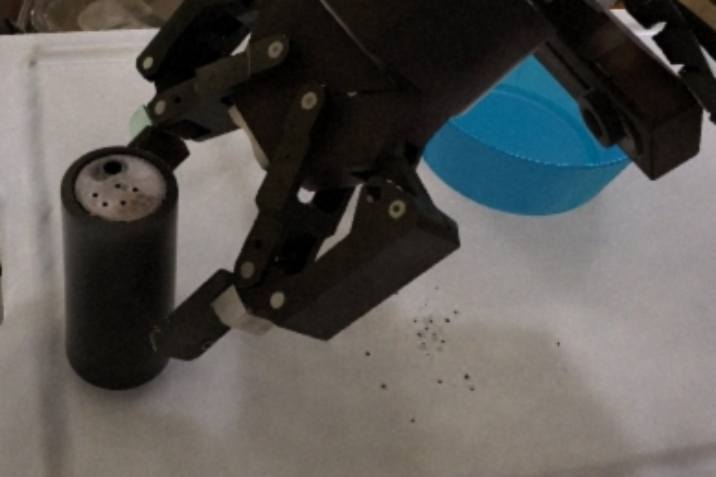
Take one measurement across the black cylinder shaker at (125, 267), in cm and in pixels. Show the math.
Real span ≈ 3.8 cm
Edge pixels: (62, 267), (176, 267)
Span in pixels = 176 - 62 = 114 px
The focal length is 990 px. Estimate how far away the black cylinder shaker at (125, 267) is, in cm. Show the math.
Distance from the camera = focal length · real span / span in pixels = 990 · 3.8 / 114 = 33.0 cm
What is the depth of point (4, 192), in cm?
43.3
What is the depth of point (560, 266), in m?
0.442
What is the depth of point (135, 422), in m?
0.363
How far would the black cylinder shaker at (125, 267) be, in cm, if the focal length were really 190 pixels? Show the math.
Distance from the camera = focal length · real span / span in pixels = 190 · 3.8 / 114 = 6.3 cm
